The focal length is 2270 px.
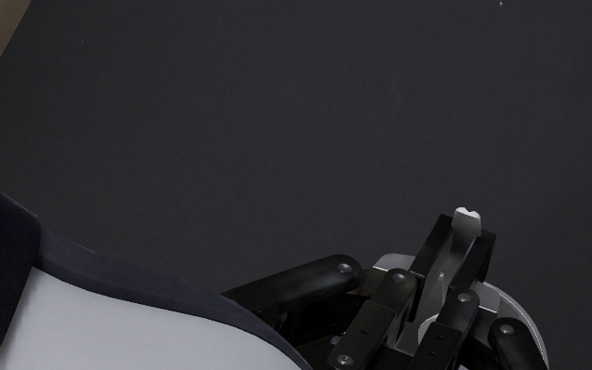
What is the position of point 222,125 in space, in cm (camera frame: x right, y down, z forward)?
(-3.5, -2.9, 108.6)

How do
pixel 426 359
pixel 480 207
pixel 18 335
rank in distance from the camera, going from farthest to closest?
pixel 480 207 → pixel 426 359 → pixel 18 335

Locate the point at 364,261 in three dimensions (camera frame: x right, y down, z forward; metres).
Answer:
(0.032, 0.036, 1.055)

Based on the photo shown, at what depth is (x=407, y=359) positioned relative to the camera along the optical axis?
0.751 m

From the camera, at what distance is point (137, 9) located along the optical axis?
1113 mm

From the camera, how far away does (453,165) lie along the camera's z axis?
42.15 inches

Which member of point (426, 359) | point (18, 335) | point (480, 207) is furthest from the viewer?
point (480, 207)

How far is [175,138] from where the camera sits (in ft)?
3.560

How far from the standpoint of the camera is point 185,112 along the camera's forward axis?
1090 mm

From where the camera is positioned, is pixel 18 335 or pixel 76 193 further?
pixel 76 193

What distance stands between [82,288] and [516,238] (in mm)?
571

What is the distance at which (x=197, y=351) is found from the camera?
508 mm

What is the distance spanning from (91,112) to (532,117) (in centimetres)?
21.2

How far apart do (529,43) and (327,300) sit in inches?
13.50

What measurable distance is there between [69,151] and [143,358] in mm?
595

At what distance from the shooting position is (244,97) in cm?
109.1

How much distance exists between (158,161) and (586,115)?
0.205 meters

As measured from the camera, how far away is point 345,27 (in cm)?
110.2

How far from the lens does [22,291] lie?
0.487 metres

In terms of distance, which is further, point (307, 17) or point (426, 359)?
point (307, 17)

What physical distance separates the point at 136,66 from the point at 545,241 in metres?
0.217

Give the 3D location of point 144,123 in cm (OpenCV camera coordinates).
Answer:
(-7.3, -3.0, 108.9)

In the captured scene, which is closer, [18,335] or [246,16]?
[18,335]
